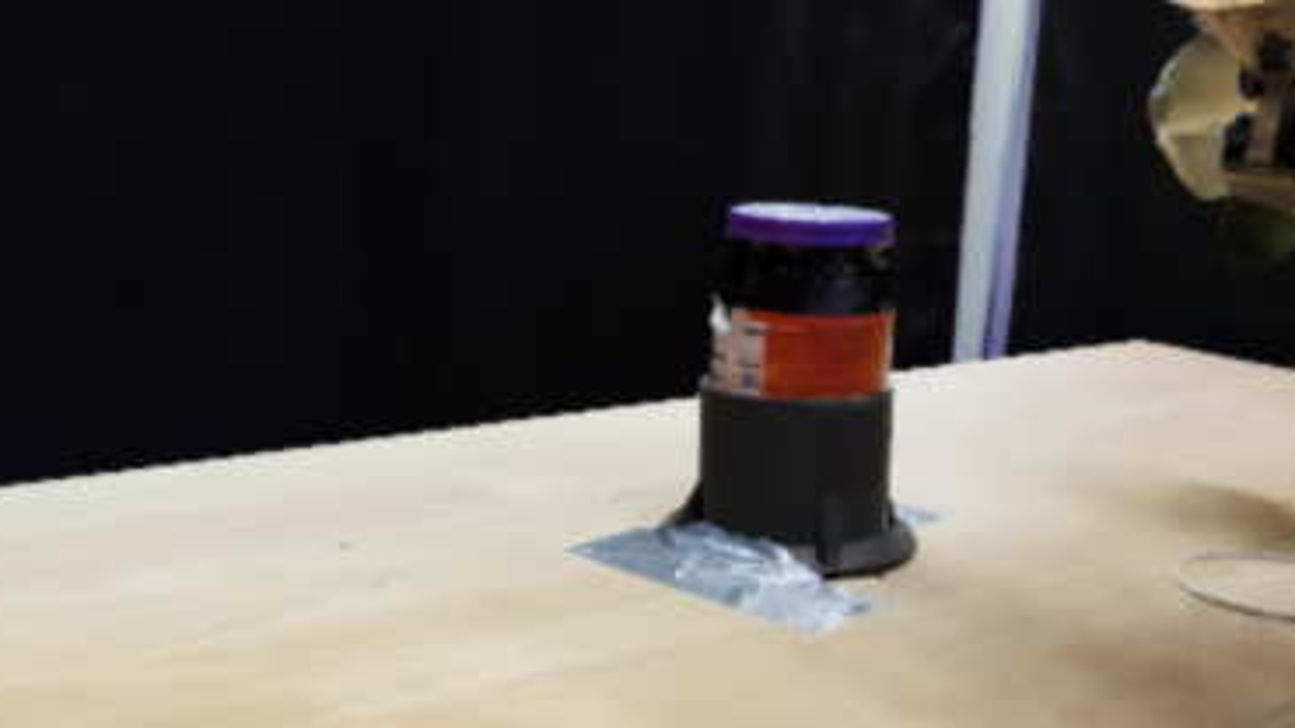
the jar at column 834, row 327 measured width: 7 cm.
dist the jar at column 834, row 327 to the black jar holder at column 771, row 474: 6 cm.
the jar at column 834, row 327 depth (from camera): 57 cm.
